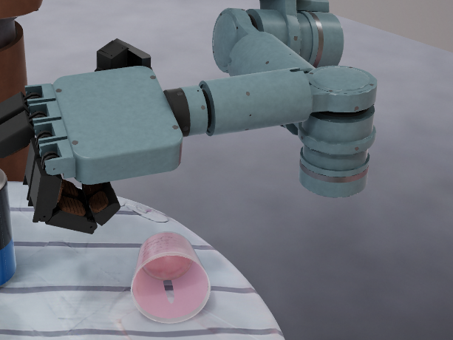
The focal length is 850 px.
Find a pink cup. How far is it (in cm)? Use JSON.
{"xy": [147, 278], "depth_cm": 85.6}
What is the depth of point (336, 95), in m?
0.73
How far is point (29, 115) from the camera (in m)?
0.71
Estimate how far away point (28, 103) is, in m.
0.71
